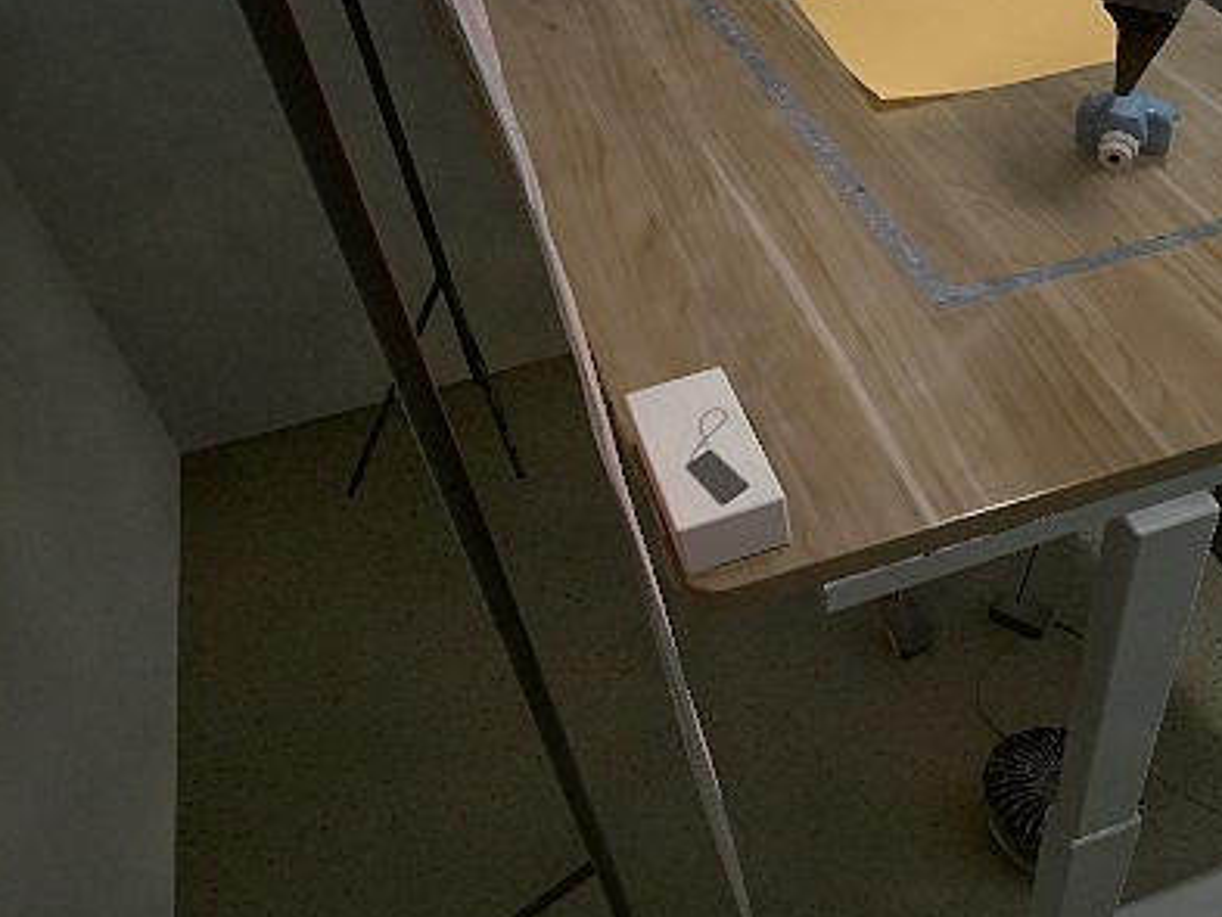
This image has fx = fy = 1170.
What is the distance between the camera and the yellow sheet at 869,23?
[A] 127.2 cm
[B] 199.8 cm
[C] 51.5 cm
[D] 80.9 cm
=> [A] 127.2 cm
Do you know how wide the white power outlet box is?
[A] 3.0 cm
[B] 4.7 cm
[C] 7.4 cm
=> [C] 7.4 cm
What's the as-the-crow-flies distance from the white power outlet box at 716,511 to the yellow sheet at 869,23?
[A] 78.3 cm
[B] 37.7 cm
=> [A] 78.3 cm
